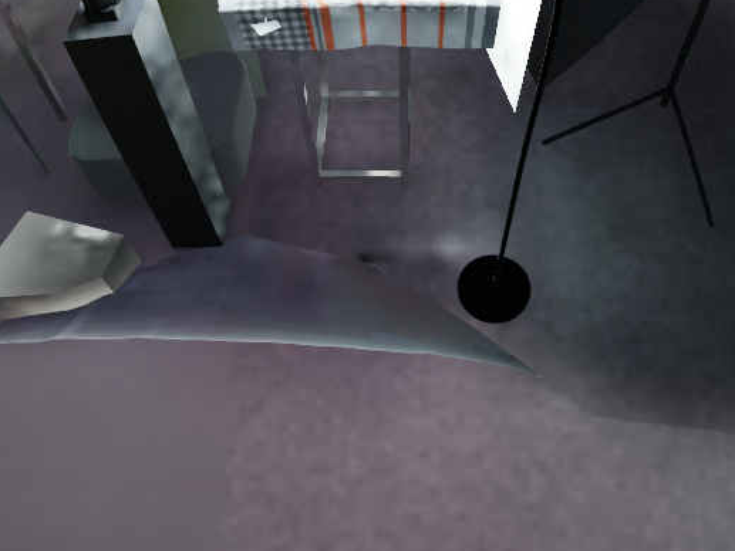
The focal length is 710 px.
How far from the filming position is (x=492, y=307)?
1.664 meters

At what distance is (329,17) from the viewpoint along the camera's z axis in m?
1.169

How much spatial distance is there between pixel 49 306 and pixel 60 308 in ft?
0.102

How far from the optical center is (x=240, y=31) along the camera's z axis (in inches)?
48.13

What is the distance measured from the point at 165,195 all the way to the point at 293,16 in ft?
1.988

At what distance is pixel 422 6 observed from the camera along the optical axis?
3.727ft

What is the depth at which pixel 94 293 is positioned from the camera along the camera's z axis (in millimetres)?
1687

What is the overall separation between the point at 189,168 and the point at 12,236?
1.967ft

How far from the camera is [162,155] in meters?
1.462

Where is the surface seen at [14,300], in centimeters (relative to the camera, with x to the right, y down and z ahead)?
(-89.6, 6.0, 165.1)

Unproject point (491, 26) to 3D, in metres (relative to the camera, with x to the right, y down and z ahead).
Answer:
(0.213, -0.439, 1.180)

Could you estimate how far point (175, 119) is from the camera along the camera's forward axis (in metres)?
1.407

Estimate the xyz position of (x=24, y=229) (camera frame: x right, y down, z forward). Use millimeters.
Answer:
(-905, -123, 1723)

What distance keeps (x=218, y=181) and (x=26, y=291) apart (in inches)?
22.13

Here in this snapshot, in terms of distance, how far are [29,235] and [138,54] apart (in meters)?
0.759

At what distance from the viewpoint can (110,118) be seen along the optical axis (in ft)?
4.438

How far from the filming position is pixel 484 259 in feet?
5.662

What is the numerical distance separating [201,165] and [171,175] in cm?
9.3
